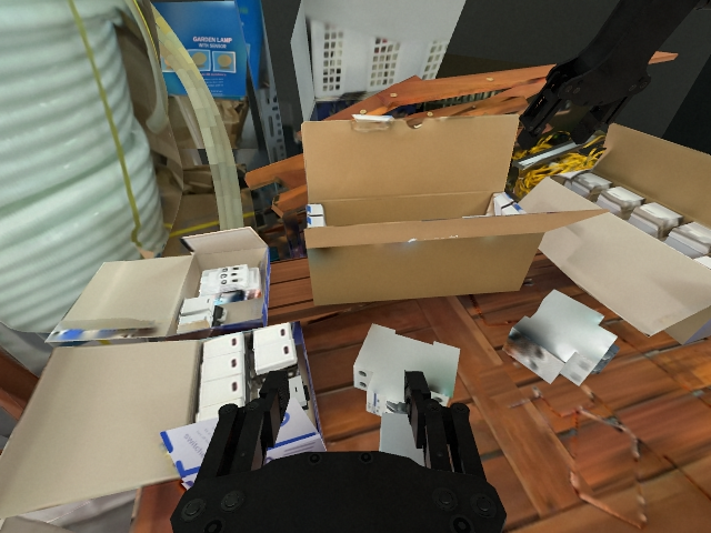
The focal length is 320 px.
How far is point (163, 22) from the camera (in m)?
0.642
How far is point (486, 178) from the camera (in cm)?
42.7
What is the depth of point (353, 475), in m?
0.095
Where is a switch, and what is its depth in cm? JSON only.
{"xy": [221, 391], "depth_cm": 27.6}
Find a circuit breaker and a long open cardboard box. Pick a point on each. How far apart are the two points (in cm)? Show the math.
Circuit breaker: at (570, 322), depth ≈ 33.5 cm
Long open cardboard box: at (420, 237), depth ≈ 33.4 cm
Gap in the image plane ≈ 18.3 cm
Depth gap = 33.5 - 33.4 = 0.1 cm
Total distance = √(gap in the image plane² + depth gap²) = √(18.3² + 0.1²) = 18.3 cm
